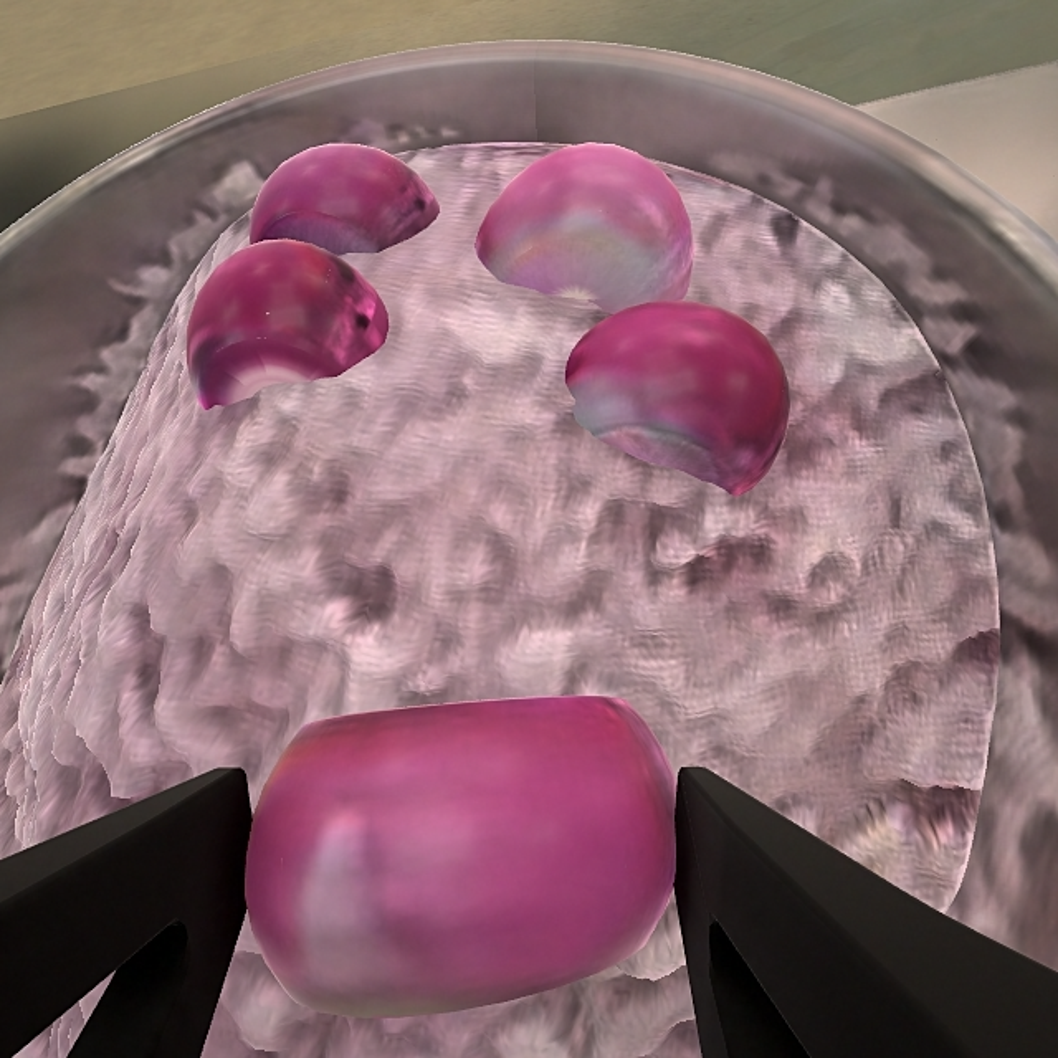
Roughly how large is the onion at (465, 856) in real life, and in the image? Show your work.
Physical size ≈ 4.4 cm
Opposite edges: (244, 876), (676, 837)
Size in pixels = √((676 − 244)² + (876 − 837)²) = 434 px
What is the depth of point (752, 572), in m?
0.127
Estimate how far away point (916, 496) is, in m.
0.147
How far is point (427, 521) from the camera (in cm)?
11.4
